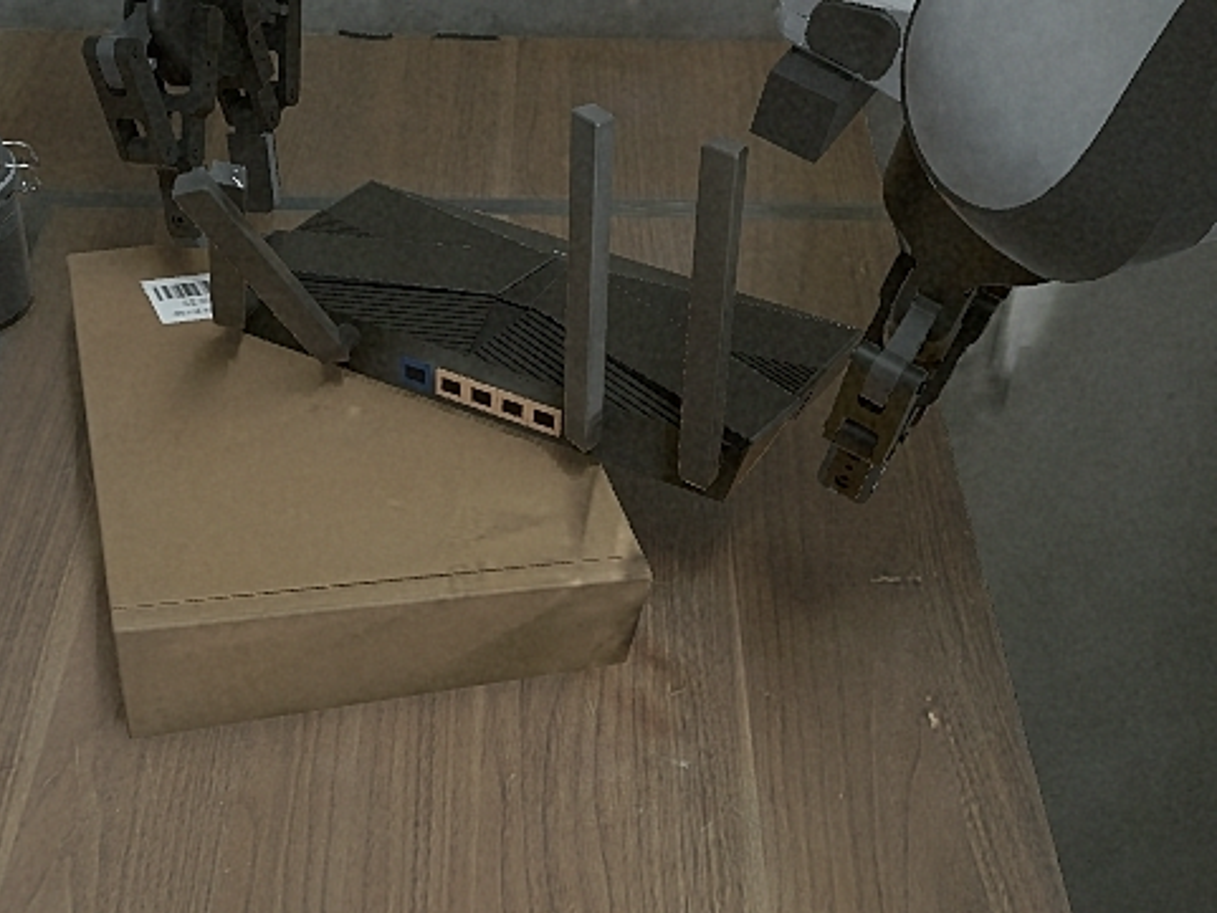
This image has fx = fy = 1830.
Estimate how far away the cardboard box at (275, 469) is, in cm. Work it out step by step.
Real size ≈ 18.4 cm
Edge pixels: (96, 497), (525, 432)
Size in pixels = √((525 − 96)² + (497 − 432)²) = 434 px
Depth = focal length × real size ÷ size in pixels = 1830 × 18.4 ÷ 434 = 77.6 cm
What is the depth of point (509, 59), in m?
1.178
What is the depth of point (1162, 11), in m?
0.391
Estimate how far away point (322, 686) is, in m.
0.729
